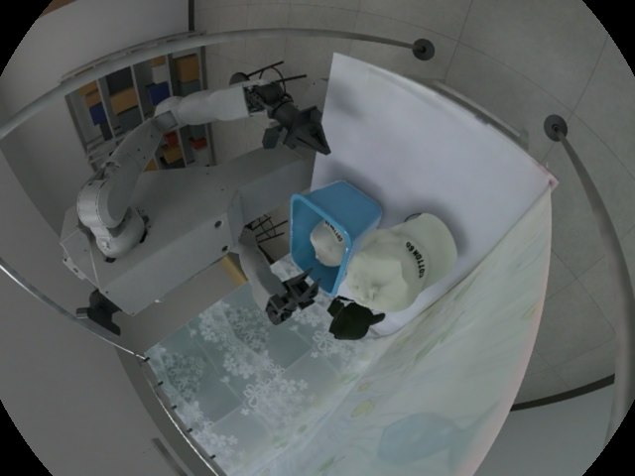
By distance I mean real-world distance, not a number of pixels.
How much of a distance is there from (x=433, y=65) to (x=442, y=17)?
269mm

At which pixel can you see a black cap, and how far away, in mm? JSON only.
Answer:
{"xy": [358, 319], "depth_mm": 766}

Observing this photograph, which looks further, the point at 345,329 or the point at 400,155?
the point at 345,329

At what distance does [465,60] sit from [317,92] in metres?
0.74

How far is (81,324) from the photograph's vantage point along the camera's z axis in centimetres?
48.9

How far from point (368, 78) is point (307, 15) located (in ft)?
4.25

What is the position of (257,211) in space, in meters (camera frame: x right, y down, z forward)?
(-0.212, -0.093, 0.845)

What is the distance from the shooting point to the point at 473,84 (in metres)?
0.81

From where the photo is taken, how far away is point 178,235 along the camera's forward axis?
0.57 meters

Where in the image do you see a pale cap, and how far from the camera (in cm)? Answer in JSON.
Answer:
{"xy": [424, 261], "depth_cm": 48.0}

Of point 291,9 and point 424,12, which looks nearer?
point 424,12

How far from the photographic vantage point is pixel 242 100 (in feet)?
1.70

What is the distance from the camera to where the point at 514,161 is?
355mm

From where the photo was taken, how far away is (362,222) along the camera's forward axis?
24.89 inches

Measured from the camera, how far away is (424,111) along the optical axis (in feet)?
1.47

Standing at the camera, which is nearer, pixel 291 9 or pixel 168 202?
pixel 168 202

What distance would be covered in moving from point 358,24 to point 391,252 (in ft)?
4.41

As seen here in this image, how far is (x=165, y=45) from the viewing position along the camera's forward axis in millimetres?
291

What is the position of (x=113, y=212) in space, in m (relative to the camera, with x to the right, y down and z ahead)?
(-0.481, -0.060, 0.437)
